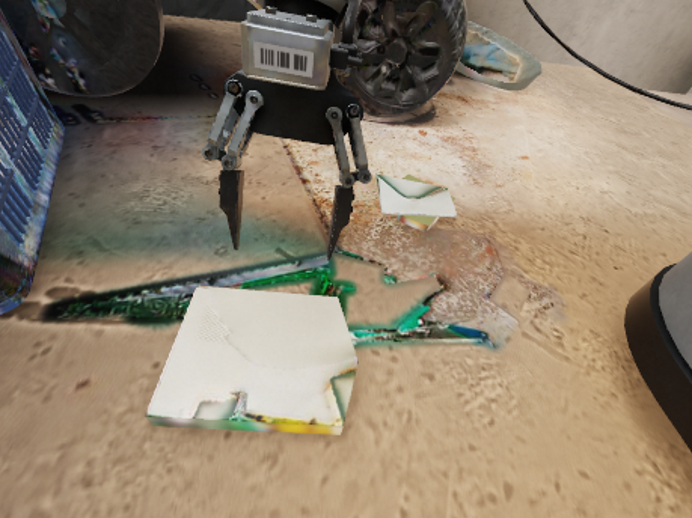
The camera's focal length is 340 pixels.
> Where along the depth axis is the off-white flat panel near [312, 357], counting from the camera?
327 mm.
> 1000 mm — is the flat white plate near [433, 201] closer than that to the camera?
Yes.
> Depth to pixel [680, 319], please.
301 mm.
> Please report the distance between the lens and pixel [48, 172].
471 mm.
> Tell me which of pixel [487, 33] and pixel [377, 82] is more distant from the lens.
Pixel [487, 33].
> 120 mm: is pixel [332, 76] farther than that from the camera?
Yes.
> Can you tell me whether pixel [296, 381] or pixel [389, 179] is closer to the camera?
Pixel [296, 381].
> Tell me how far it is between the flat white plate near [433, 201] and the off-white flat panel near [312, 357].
329 mm.
